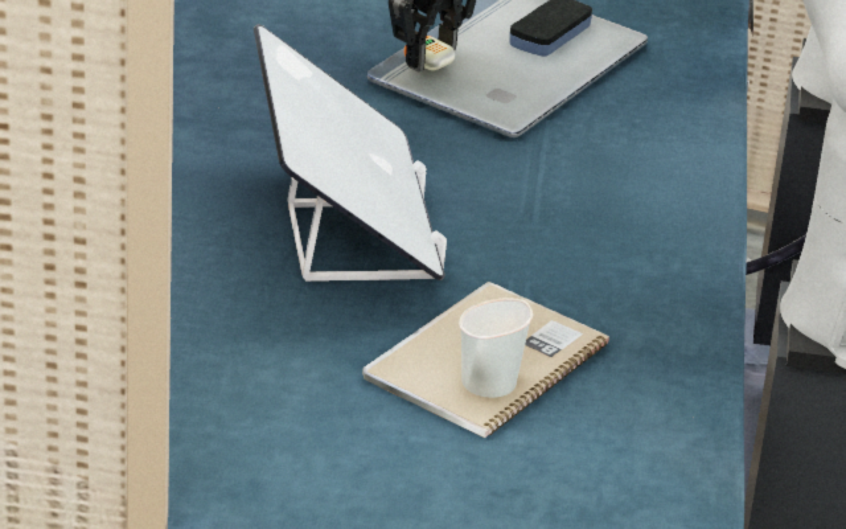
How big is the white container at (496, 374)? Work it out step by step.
Physical size ≈ 9.7 cm
Edges: (477, 395), (500, 298)
Apparent size = √((500 − 477)² + (395 − 298)²) = 100 px
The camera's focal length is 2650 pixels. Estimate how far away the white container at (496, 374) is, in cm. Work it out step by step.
Depth = focal length × physical size ÷ apparent size = 2650 × 9.7 ÷ 100 = 257.0 cm
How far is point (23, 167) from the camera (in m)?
2.146
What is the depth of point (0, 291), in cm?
221.6
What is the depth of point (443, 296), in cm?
273.5
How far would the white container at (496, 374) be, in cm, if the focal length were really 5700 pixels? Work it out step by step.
Depth = focal length × physical size ÷ apparent size = 5700 × 9.7 ÷ 100 = 552.9 cm
